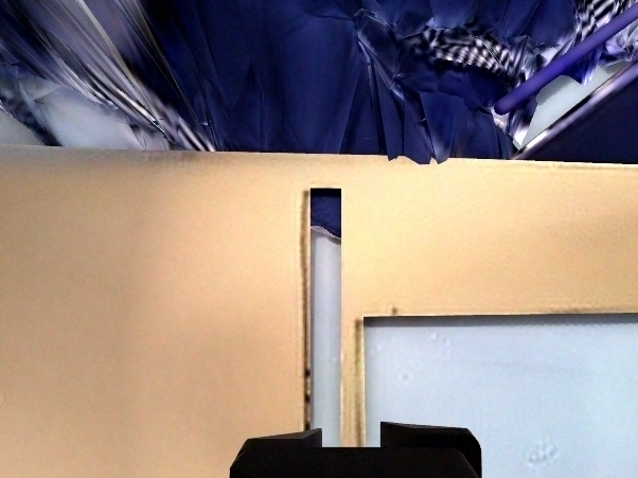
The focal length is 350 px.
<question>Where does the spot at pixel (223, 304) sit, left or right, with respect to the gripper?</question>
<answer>left</answer>
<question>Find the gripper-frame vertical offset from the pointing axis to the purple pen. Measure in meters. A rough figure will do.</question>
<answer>up by 0.24 m</answer>
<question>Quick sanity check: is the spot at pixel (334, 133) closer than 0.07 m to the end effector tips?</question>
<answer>no</answer>
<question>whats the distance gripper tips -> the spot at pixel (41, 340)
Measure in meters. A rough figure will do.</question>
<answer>about 0.19 m</answer>
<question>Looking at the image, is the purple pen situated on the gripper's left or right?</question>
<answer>right</answer>
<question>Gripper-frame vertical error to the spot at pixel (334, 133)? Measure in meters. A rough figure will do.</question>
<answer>up by 0.17 m</answer>
